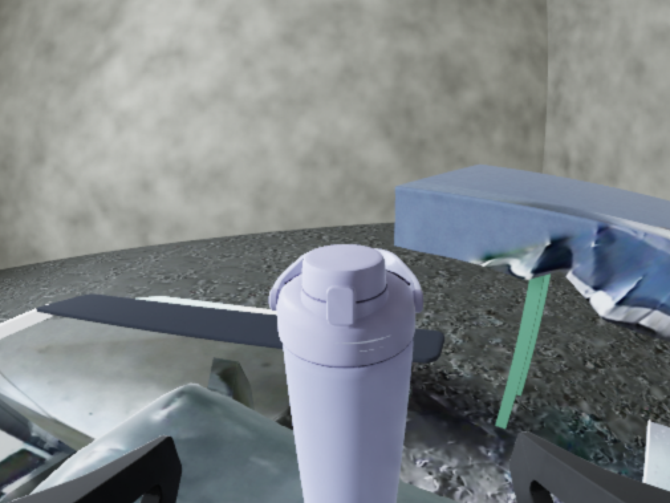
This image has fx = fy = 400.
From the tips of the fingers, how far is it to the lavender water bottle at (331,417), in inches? Around 3 in, I'd say.
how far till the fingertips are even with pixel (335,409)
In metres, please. Estimated 0.07 m.
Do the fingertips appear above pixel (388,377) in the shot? No.
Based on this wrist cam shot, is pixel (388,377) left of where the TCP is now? No.
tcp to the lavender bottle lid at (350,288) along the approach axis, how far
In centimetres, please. 7 cm in the pointing direction.
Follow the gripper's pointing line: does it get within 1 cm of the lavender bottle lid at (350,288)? No.
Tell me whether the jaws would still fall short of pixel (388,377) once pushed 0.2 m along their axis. No.
